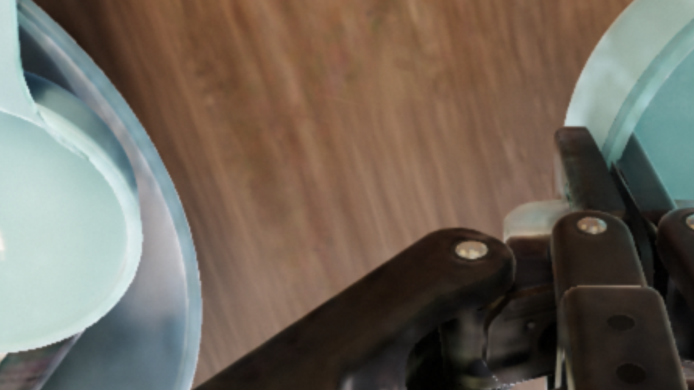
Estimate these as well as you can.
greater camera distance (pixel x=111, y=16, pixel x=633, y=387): pixel x=111, y=16
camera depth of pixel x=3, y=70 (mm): 162
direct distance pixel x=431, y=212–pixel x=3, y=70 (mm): 133
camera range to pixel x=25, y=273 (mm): 210
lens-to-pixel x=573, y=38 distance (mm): 240
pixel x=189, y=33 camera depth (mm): 233
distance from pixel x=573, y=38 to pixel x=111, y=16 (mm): 121
